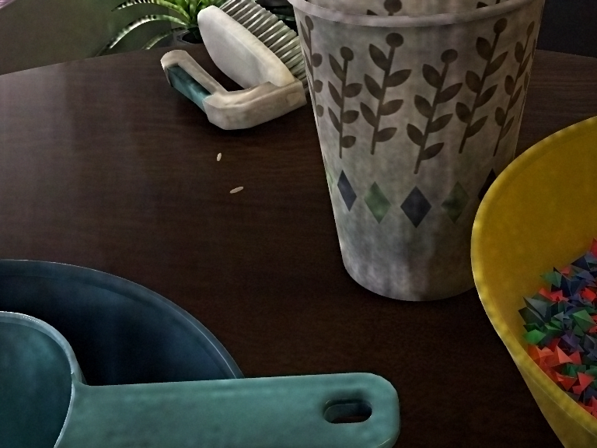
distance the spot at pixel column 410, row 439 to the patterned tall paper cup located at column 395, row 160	9 cm
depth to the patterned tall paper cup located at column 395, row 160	26 cm
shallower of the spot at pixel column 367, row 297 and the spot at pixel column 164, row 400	the spot at pixel column 164, row 400
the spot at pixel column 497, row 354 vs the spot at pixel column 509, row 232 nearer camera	the spot at pixel column 509, row 232
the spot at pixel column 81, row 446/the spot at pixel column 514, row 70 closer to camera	the spot at pixel column 81, row 446
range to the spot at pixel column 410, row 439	25 cm
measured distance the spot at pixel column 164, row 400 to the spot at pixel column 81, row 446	2 cm
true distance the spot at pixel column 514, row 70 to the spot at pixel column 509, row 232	5 cm
